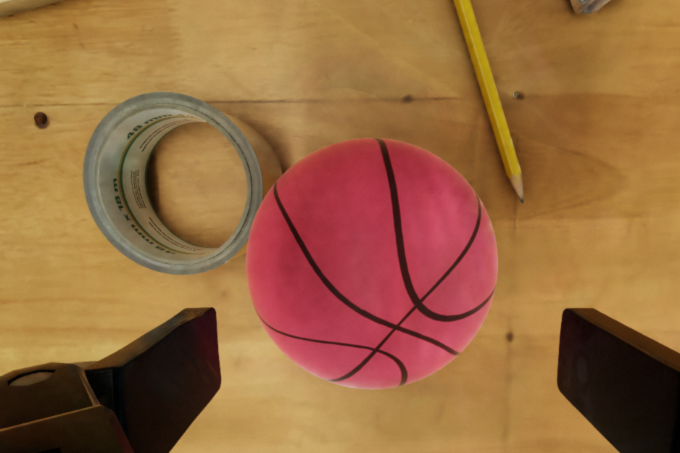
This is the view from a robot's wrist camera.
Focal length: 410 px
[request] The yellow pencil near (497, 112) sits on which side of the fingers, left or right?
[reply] right
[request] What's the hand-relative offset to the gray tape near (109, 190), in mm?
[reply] 141 to the left, then 35 up, then 107 forward
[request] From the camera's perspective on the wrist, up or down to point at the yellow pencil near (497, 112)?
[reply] up
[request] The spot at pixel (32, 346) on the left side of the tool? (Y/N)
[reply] Y
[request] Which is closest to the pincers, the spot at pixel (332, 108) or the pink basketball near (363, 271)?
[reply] pink basketball near (363, 271)
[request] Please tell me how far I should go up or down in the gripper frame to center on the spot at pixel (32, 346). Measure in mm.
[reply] 66 down
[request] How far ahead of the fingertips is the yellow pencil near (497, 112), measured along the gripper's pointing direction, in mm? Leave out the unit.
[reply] 143
